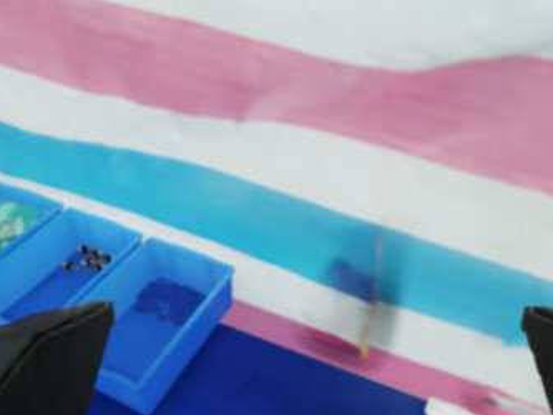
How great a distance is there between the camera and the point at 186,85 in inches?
16.06

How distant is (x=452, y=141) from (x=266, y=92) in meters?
0.14

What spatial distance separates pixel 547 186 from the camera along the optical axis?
1.013 ft

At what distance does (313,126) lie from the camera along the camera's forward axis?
0.37 m

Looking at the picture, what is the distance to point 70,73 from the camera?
0.45 m

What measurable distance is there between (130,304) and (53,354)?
403 mm

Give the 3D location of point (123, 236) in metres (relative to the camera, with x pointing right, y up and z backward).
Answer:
(-0.146, -0.032, -0.482)

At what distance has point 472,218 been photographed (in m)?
0.34

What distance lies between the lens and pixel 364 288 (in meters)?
0.42

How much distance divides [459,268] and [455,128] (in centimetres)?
11.1

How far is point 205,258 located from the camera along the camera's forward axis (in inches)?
17.45

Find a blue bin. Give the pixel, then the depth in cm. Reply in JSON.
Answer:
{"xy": [141, 349], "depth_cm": 42.1}

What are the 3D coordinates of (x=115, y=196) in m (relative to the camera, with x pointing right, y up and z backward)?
(-0.158, 0.006, -0.500)

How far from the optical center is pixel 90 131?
473mm
